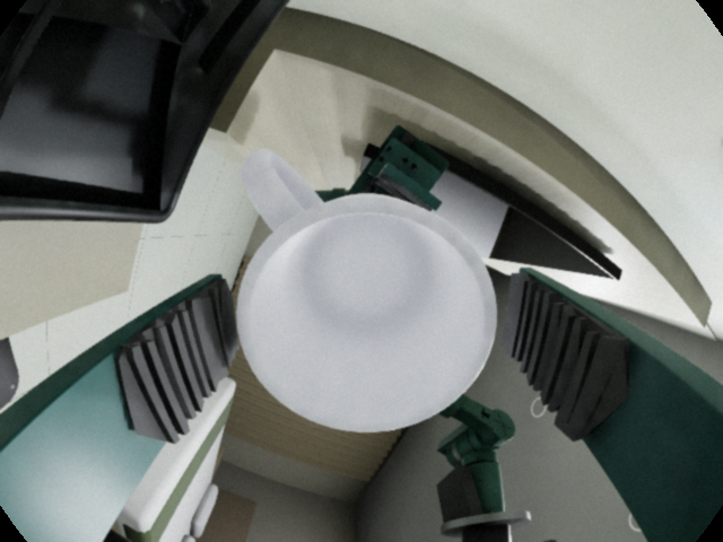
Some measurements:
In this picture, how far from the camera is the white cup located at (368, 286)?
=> 12.4 cm
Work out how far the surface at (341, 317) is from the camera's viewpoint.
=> 12.6 cm
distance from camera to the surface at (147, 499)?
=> 93.9 cm
